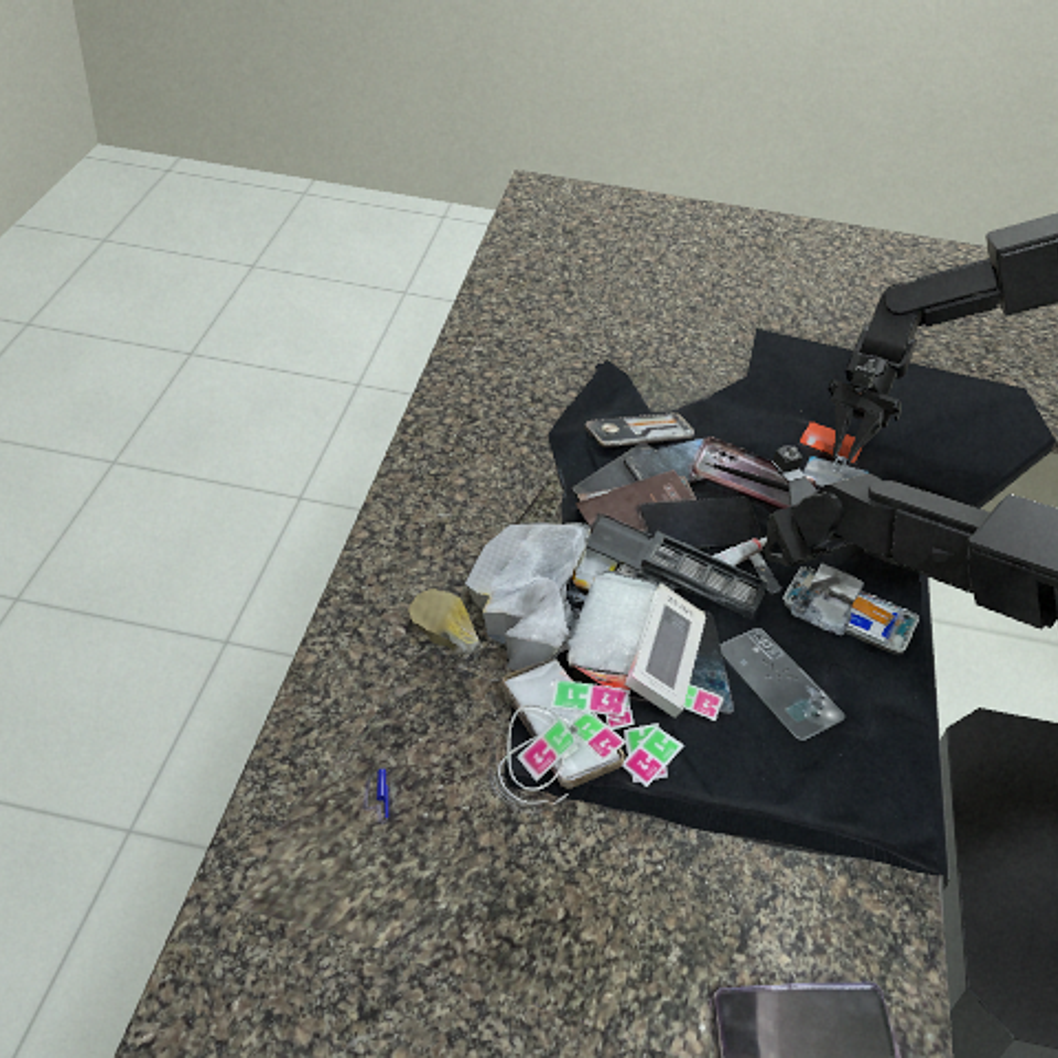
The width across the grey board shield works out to 0.07 m.
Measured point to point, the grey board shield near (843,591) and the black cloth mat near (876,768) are 0.27 m apart.
